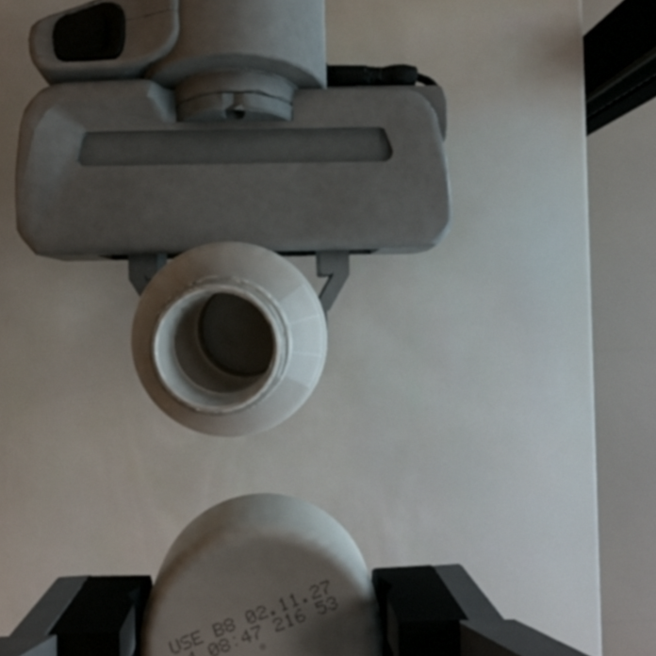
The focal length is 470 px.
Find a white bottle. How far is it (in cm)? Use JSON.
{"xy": [247, 359], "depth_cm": 29.7}
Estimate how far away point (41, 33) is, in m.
0.20
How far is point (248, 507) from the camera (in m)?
0.08
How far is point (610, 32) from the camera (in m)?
0.32
